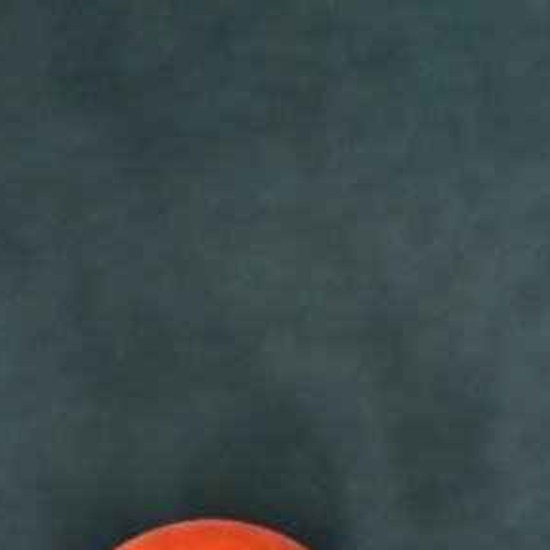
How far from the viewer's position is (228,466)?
18.2 cm

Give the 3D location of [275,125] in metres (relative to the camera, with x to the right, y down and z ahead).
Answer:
(0.000, -0.022, 0.179)

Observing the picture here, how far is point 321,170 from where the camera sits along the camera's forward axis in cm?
17.9

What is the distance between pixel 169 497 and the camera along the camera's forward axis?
182mm

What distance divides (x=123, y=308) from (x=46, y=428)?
2.2 centimetres

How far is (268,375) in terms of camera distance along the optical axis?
0.595 ft

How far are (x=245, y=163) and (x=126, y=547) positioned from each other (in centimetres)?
6.0

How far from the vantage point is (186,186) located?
0.179 metres

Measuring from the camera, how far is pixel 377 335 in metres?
0.181

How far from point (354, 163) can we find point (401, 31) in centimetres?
2.0

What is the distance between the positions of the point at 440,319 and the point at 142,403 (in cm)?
4.8

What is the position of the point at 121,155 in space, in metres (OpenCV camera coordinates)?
(-0.023, -0.018, 0.179)

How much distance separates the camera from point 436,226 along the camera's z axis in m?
0.180

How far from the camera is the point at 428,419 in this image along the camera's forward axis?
0.182 metres

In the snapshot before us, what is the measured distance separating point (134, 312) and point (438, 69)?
5.8cm

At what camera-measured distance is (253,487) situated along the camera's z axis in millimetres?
182

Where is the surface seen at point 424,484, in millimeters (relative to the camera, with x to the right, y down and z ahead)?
(24, 33, 182)
